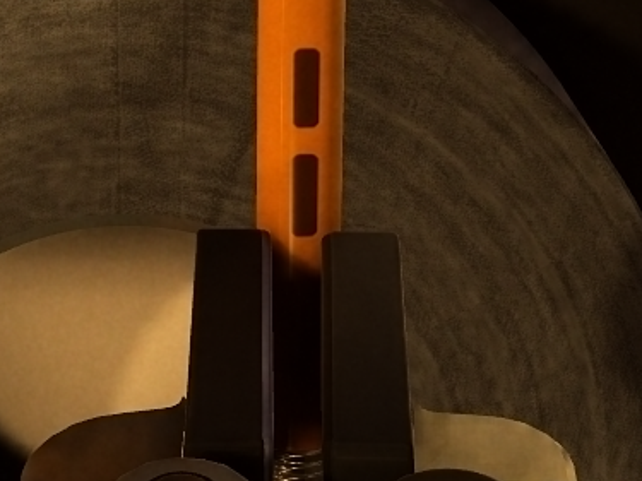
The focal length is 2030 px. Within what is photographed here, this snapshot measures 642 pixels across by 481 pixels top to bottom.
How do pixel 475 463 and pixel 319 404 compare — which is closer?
pixel 475 463

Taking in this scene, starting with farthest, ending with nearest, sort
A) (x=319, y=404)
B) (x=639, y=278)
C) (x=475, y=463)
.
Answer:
(x=639, y=278)
(x=319, y=404)
(x=475, y=463)

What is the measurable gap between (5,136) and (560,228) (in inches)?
2.91

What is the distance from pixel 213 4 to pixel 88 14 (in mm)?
16

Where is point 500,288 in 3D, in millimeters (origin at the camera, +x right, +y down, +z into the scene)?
(24, 6, 272)

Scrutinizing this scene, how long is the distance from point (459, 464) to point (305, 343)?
32mm

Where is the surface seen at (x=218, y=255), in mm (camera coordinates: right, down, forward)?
(-9, 1, 177)

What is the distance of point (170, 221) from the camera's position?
0.265 metres

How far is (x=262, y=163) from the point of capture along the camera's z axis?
0.181 metres

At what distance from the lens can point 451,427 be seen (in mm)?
160

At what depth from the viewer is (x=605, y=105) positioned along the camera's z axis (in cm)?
31.4

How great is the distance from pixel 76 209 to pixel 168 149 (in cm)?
1.4

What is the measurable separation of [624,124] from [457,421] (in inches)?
6.37

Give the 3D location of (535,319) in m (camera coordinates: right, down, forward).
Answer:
(0.029, 0.011, 0.273)

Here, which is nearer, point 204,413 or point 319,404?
point 204,413

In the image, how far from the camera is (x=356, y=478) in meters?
0.153

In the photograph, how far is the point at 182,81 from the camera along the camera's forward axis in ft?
0.854

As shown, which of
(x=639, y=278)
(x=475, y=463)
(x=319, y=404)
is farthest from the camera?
(x=639, y=278)

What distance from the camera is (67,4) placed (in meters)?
0.257

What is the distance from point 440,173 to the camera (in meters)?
0.266

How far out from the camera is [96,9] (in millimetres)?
257

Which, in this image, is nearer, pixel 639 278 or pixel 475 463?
pixel 475 463
